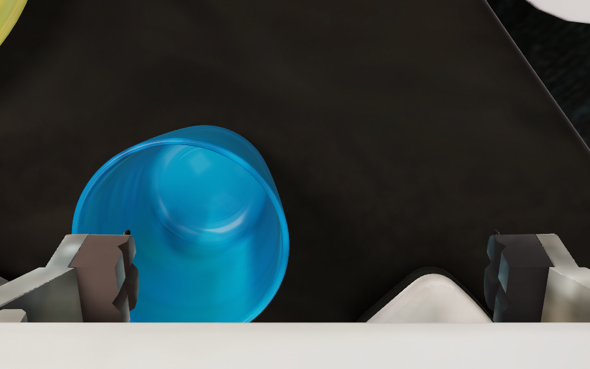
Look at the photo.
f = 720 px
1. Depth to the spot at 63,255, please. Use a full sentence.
The z-distance from the camera to the spot at 63,255 is 0.155 meters.
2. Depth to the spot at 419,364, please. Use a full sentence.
The z-distance from the camera to the spot at 419,364 is 0.107 meters.
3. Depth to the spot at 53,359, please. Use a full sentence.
The z-distance from the camera to the spot at 53,359 is 0.108 meters.
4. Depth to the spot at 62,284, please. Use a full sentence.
The z-distance from the camera to the spot at 62,284 is 0.148 meters.
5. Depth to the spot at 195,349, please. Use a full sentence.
The z-distance from the camera to the spot at 195,349 is 0.110 meters.
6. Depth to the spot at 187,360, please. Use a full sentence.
The z-distance from the camera to the spot at 187,360 is 0.108 meters.
